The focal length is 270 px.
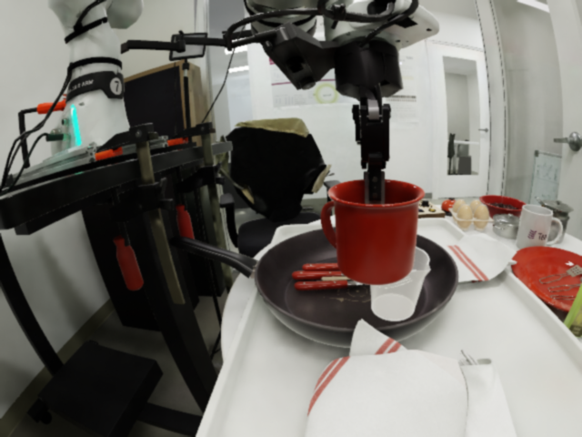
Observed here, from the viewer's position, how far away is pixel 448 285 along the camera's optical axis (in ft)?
1.09

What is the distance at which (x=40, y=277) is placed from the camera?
951 millimetres

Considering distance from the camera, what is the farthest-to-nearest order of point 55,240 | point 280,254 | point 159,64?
1. point 159,64
2. point 55,240
3. point 280,254

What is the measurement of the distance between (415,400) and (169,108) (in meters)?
1.58

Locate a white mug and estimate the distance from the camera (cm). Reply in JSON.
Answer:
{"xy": [530, 219], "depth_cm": 42.3}

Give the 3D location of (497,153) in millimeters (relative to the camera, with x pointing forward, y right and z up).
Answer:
(1416, 1406, 442)

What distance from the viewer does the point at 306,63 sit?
0.867ft

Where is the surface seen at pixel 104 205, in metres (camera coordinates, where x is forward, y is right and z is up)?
(1.108, -0.923, 0.065)

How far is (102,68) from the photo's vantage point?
35.0 centimetres

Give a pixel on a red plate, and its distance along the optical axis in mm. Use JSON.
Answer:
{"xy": [541, 265], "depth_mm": 378}

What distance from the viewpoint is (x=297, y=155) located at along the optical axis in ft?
5.13

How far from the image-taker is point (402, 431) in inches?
5.73

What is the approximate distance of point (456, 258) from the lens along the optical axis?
433 millimetres

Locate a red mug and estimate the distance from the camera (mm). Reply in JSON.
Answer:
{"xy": [381, 243], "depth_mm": 216}

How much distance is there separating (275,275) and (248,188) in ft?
3.52

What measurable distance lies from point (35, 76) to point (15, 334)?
1331 mm

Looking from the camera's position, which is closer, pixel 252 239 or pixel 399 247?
pixel 399 247

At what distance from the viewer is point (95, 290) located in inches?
54.33

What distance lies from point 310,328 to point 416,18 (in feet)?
1.08

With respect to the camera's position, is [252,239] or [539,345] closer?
[539,345]
